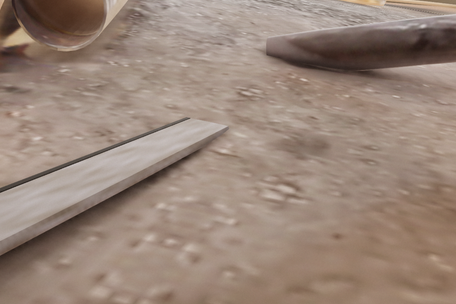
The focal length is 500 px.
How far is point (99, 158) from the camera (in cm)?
17.8
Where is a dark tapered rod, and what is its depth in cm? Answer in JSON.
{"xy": [351, 50], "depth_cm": 35.7}
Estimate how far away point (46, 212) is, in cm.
13.3
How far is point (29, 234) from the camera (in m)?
0.125
